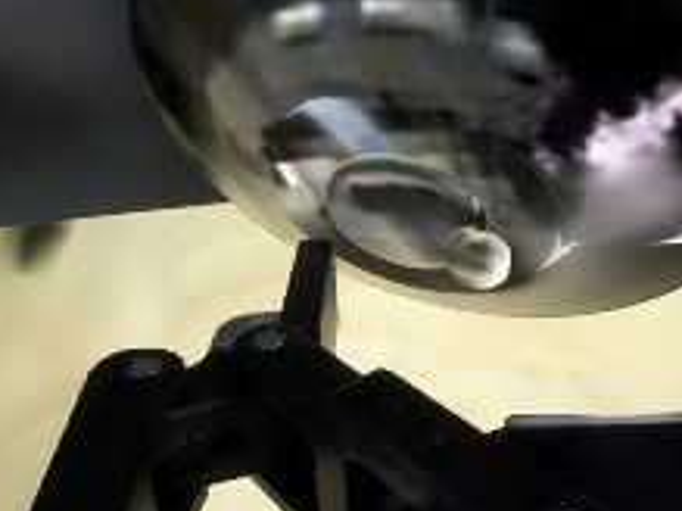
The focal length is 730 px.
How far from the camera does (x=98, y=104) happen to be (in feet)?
0.59

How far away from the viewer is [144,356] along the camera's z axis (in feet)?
0.37

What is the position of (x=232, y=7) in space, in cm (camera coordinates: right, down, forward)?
(-1.9, -4.5, 13.2)

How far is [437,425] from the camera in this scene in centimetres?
8.8

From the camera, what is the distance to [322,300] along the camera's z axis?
131 millimetres

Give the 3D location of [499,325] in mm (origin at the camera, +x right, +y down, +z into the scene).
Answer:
(103, 44, 449)

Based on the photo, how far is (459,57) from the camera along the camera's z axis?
0.12 metres

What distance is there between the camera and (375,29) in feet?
0.39

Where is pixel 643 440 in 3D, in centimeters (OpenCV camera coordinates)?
(4.0, 2.4, 9.2)

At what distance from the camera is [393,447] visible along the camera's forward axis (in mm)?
85

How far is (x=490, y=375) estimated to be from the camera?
1.402 feet

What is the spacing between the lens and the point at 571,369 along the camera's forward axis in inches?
17.93
